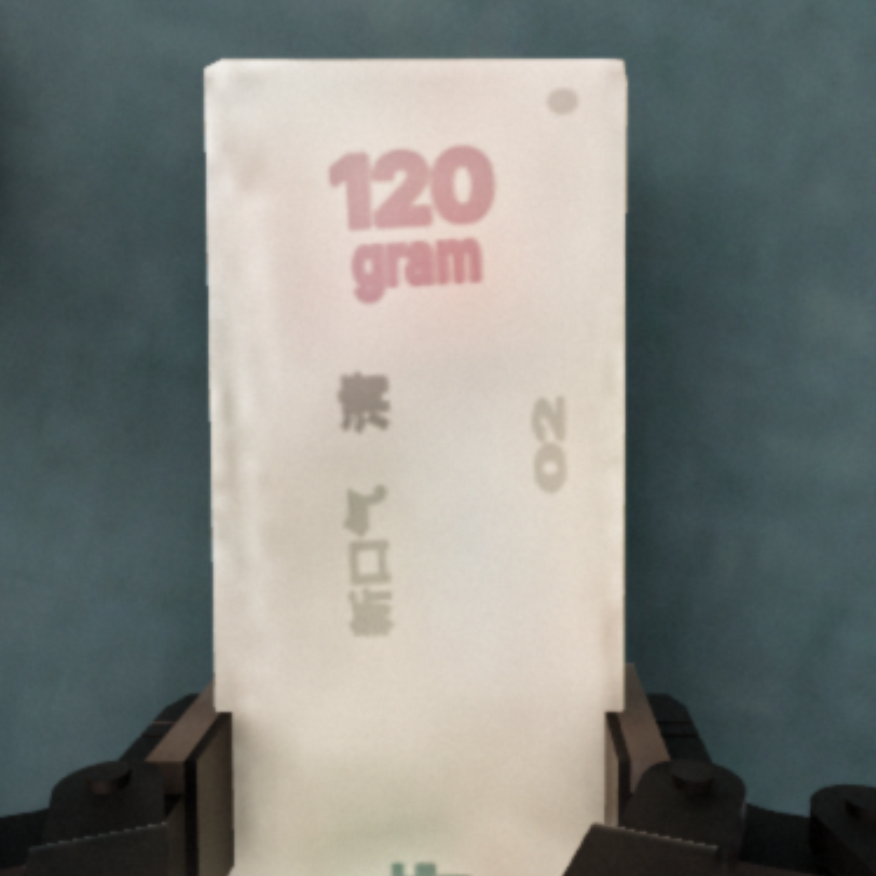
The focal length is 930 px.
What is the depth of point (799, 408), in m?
0.189
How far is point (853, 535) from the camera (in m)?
0.190
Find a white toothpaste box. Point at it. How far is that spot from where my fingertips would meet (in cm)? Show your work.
Where the fingertips would meet: pixel (430, 730), depth ≈ 15.0 cm
White toothpaste box: pixel (340, 413), depth ≈ 12.9 cm
Forward = object depth - fingertip depth = 12.9 - 15.0 = -2.1 cm
Right of the fingertips ≈ -1.1 cm
Down from the fingertips ≈ -5.2 cm
Straight-line distance = √(forward² + right² + down²) = √((-2.1)² + (-1.1)² + (-5.2)²) = 5.7 cm
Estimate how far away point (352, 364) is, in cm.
12.9
